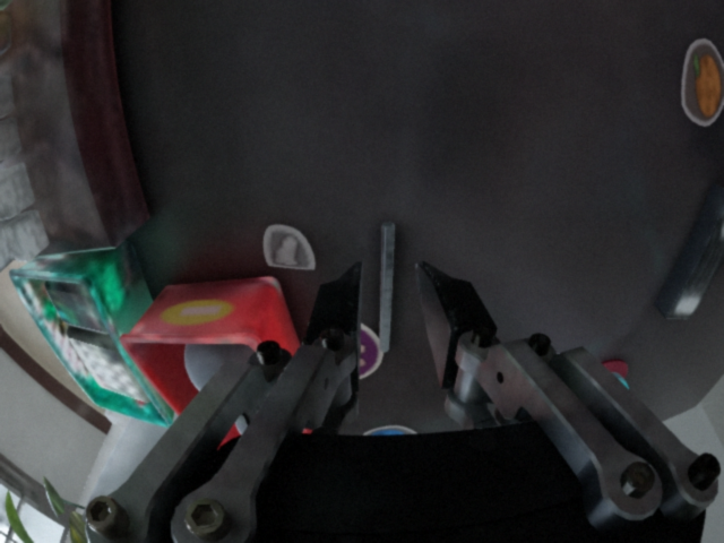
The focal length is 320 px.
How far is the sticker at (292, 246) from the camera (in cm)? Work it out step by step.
True size ≈ 2.6 cm
Edge pixels: (263, 246), (311, 246)
Size in pixels = 311 - 263 = 48 px
Distance = focal length * true size / size in pixels = 320 * 2.6 / 48 = 17.3 cm
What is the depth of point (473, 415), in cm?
6.7
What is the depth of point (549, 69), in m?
0.111
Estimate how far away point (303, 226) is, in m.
0.162
